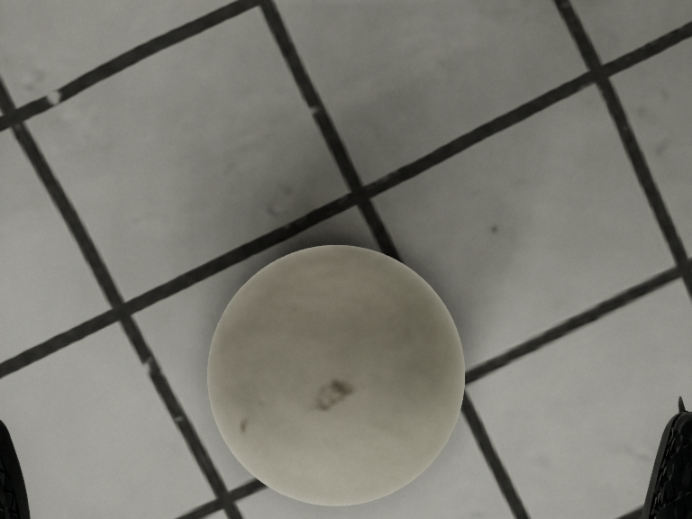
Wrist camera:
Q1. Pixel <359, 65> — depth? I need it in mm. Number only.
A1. 125

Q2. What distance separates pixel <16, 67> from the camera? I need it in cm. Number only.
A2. 12.2

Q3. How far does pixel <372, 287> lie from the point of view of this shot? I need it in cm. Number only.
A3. 9.7

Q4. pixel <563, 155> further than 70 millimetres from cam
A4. yes

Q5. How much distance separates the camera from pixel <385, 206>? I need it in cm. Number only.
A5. 12.7

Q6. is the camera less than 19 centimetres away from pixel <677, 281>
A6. yes

